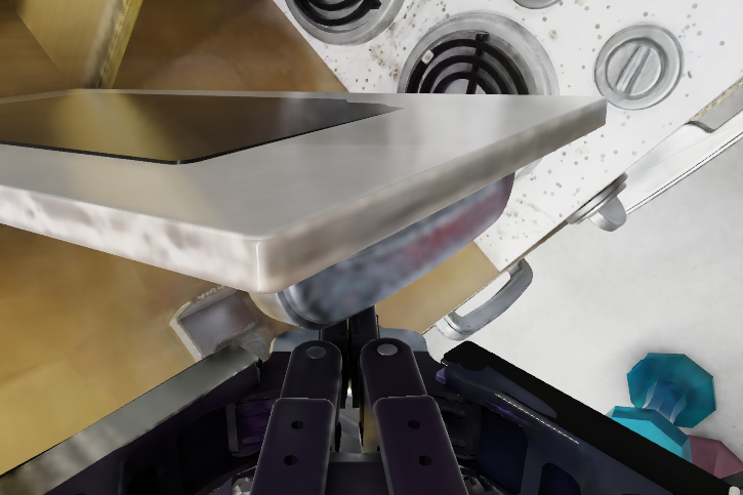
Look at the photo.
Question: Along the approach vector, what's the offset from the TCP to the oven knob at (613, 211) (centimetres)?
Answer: about 30.8 centimetres

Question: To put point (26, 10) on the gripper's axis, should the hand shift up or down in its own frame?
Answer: up

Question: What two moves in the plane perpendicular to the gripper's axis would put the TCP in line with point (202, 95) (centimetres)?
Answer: left: 6.3 centimetres; up: 3.7 centimetres

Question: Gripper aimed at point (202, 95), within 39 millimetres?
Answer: no

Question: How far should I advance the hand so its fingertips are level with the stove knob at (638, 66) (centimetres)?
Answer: about 24.8 centimetres

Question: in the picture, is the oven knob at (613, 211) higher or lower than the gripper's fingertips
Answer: higher

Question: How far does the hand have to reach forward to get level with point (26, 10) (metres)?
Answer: about 0.264 metres

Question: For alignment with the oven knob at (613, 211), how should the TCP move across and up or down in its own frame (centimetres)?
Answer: right: 21.7 centimetres; down: 9.1 centimetres

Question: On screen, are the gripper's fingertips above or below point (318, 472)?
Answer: above

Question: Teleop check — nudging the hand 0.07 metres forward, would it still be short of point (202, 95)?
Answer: yes

